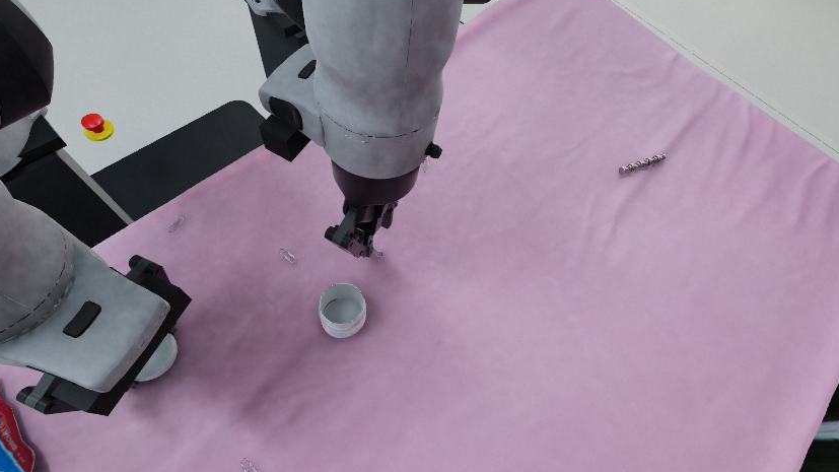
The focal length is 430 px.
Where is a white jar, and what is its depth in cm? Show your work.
Position in the image: (349, 302)
Edge pixels: (342, 283), (342, 338)
Span in pixels = 338 − 283 = 55 px
True span ≈ 6.0 cm
Depth = focal length × true span ÷ span in pixels = 430 × 6.0 ÷ 55 = 46.9 cm
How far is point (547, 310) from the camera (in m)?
0.514
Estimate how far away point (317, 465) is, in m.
0.416
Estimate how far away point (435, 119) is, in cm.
29.4
